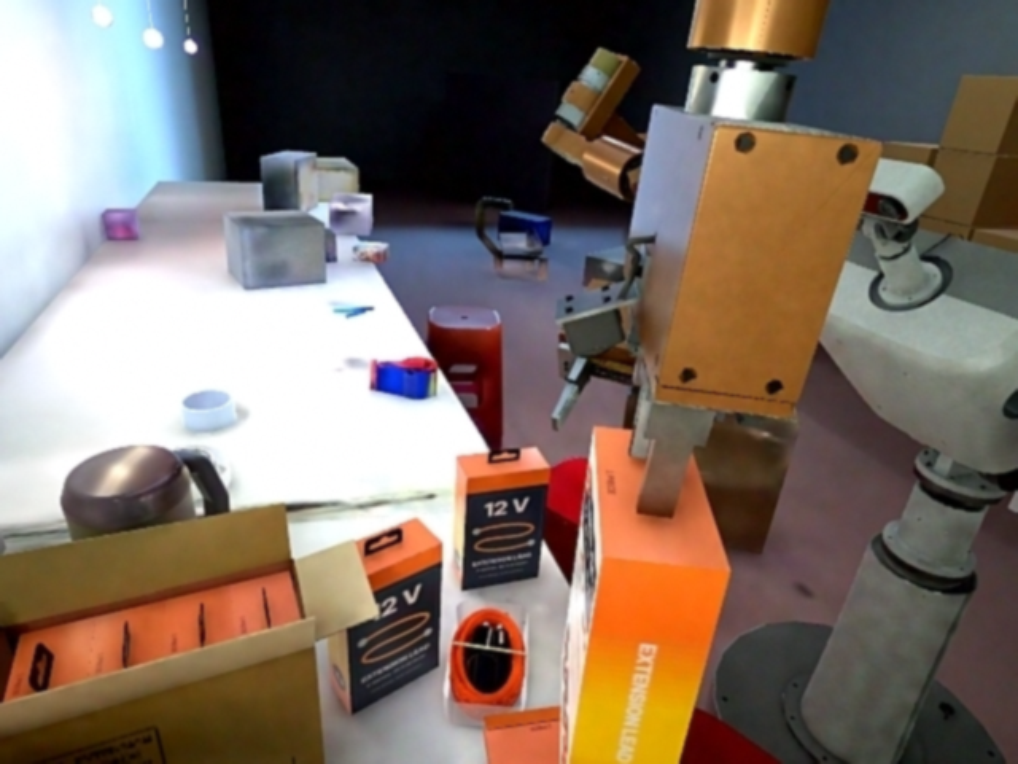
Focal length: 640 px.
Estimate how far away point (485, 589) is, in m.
0.86
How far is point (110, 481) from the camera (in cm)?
65.0
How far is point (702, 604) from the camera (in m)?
0.27
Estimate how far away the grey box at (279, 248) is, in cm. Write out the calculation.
True span ≈ 31.3 cm
Edges: (226, 251), (325, 247)
Apparent span = √((325 - 226)² + (251 - 247)²) = 99 px
Depth = focal length × true span / apparent span = 640 × 31.3 / 99 = 202.3 cm
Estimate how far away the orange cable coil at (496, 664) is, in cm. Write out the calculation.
True span ≈ 9.0 cm
Edges: (447, 662), (527, 666)
Apparent span = √((527 - 447)² + (666 - 662)²) = 80 px
Depth = focal length × true span / apparent span = 640 × 9.0 / 80 = 72.0 cm
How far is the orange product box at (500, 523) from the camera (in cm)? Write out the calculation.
True span ≈ 18.7 cm
Edges: (498, 584), (503, 450)
Apparent span = √((503 - 498)² + (584 - 450)²) = 134 px
Depth = focal length × true span / apparent span = 640 × 18.7 / 134 = 89.3 cm
